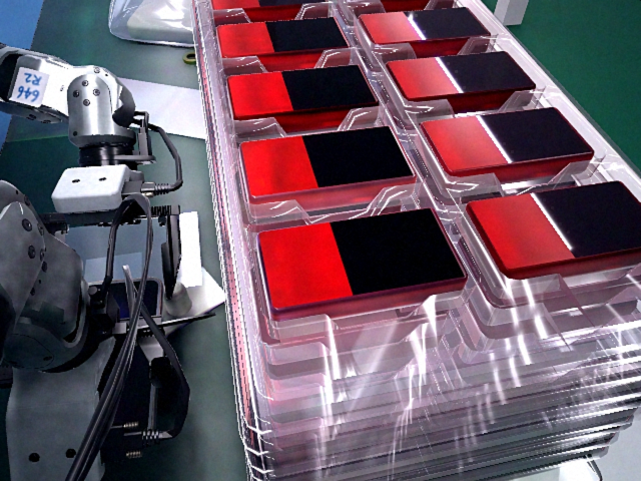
The z-distance from the camera to the spot at pixel 117,349 is 353 mm.
The real-world distance between the spot at pixel 558,113 and the spot at pixel 574,79 is approximately 581 mm.
Checking the spot at pixel 32,162 against the spot at pixel 200,422, the farther from the camera turns out to be the spot at pixel 32,162.
Measured point to point, the spot at pixel 295,295 and the spot at pixel 117,349 are 151 mm apart.
From where the picture was taken, the spot at pixel 574,79 is about 890 mm away.
